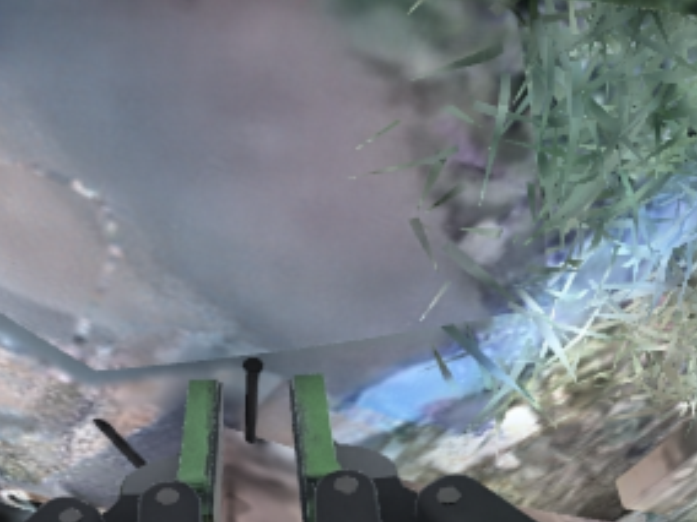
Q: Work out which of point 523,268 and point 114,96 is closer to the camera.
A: point 114,96
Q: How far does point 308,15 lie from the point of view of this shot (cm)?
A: 10.2 cm
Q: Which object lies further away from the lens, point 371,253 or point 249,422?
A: point 249,422
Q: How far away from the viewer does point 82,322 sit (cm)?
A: 14.3 cm
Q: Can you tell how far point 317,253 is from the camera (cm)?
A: 13.5 cm
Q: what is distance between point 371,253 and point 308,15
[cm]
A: 5.4 cm
